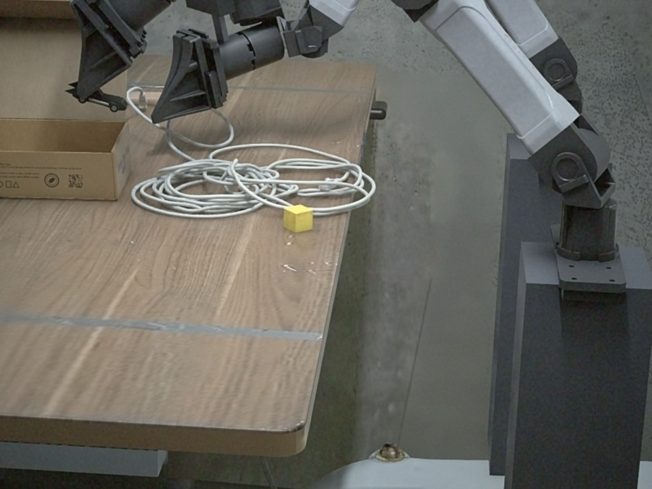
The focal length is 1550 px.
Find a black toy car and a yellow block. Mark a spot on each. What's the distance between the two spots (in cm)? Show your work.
Black toy car: pixel (98, 95), depth ≈ 186.8 cm
Yellow block: pixel (299, 219), depth ≈ 180.8 cm
Difference across the image ≈ 28.5 cm
Depth difference = 186.8 - 180.8 = 6.0 cm
Distance = √(difference across the image² + depth difference²) = √(28.5² + 6.0²) = 29.1 cm
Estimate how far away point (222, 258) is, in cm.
172.1
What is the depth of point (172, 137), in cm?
220.4
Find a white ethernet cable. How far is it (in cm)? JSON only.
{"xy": [200, 170], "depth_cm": 197.9}
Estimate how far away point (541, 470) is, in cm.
174.9
